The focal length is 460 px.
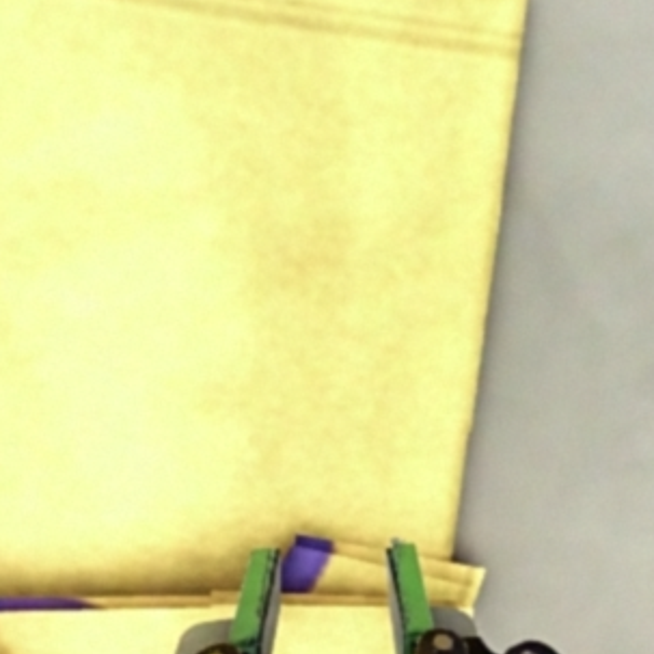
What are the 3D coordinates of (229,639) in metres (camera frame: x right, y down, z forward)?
(-0.022, 0.074, 0.106)

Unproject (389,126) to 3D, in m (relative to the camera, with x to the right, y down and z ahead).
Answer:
(0.022, -0.064, 0.151)

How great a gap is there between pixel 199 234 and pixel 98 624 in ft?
0.441

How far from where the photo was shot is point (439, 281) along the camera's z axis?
15.6 centimetres

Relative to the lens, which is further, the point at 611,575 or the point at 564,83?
the point at 611,575

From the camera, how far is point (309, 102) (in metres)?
0.151

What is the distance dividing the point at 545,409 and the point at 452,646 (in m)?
0.100

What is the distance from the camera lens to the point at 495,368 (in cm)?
16.5

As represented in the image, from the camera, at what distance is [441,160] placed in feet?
0.495

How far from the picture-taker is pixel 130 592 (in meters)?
0.175

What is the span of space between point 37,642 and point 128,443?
0.070 m

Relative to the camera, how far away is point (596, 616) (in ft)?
0.582

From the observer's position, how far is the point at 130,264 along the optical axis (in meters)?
0.159

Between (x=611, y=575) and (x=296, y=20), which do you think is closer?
(x=296, y=20)

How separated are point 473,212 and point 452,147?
0.072 ft

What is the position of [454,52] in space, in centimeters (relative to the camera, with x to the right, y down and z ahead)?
(4.2, -8.6, 14.6)

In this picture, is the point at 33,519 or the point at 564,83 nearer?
the point at 564,83

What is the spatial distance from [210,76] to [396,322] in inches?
3.75

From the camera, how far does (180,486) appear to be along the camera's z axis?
0.170 m

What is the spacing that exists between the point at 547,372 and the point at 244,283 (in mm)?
116

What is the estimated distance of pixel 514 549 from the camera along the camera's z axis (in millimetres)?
175
